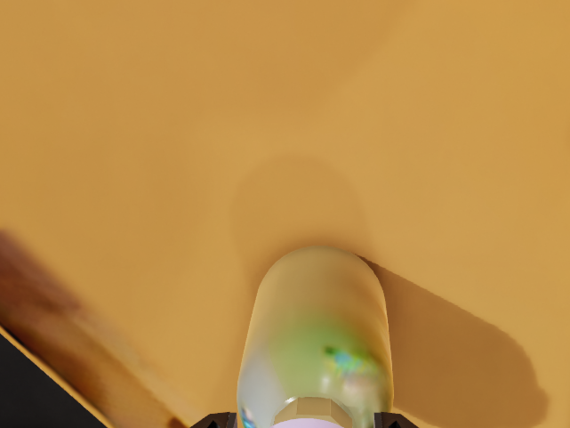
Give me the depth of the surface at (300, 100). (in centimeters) About 24.2 cm
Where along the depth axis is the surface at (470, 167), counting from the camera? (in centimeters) About 24.5 cm
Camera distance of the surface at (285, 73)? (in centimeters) About 24.0 cm
